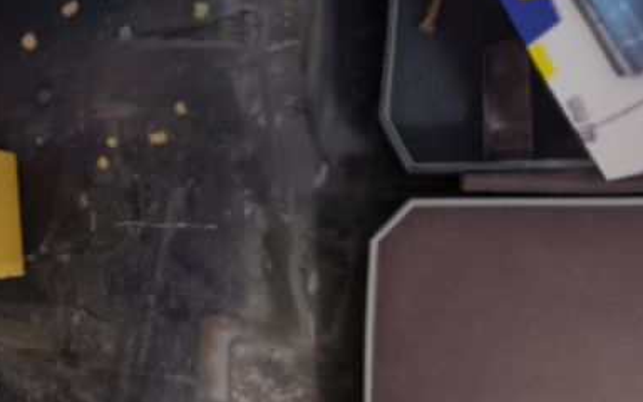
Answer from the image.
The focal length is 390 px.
Q: does pixel [555, 350] sit further than 8 centimetres away from the lens
A. No
B. Yes
A: B
Q: Is pixel [561, 67] or pixel [627, 237] the nearer one?
A. pixel [627, 237]
B. pixel [561, 67]
A: B
Q: distance from camera to pixel [580, 131]?
A. 15.4 centimetres
B. 31.9 centimetres
A: A
Q: does pixel [409, 86] exceed 30 centimetres in distance from the camera
A. No
B. Yes
A: A
Q: In the actual world, pixel [409, 86] is how far from pixel [580, 131]?
A. 1.6 centimetres
B. 0.8 centimetres
C. 3.2 centimetres
D. 6.7 centimetres
A: D
Q: Range to pixel [483, 66]?
A. 3.6 centimetres
B. 6.3 centimetres
C. 11.0 centimetres
D. 19.2 centimetres
A: D
Q: Let me check the distance from pixel [627, 237] to pixel [488, 277].
A. 8.6 centimetres
B. 4.5 centimetres
C. 2.4 centimetres
D. 16.2 centimetres
A: B
